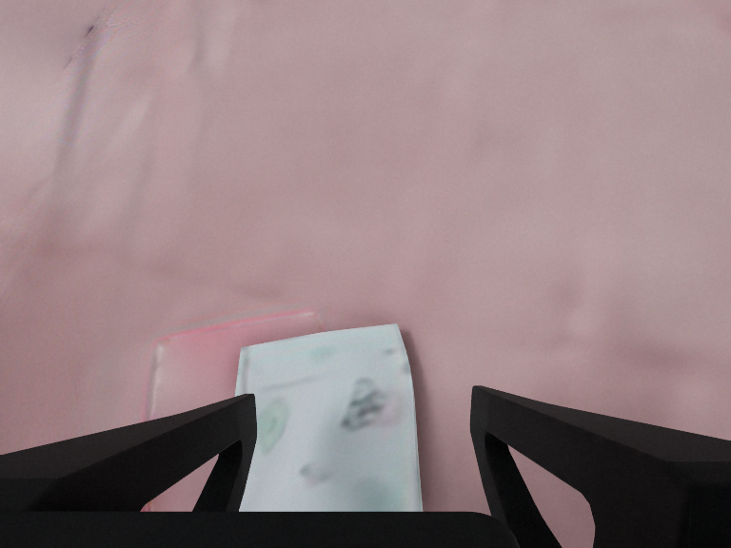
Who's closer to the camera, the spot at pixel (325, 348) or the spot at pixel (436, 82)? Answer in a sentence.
Pretty sure it's the spot at pixel (325, 348).

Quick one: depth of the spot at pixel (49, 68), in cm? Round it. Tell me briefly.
24 cm.

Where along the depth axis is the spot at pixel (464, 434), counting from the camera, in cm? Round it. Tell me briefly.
18 cm from the camera.

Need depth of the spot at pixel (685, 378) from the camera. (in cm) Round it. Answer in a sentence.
The spot at pixel (685, 378) sits about 19 cm away.

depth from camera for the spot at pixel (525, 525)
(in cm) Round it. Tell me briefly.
Roughly 9 cm from the viewpoint.

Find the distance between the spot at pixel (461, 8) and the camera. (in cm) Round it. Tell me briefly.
Estimated at 27 cm.

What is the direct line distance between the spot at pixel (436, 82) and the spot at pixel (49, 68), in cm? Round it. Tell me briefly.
Just about 22 cm.

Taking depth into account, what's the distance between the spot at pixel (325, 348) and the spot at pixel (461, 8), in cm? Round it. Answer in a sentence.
It's about 23 cm.

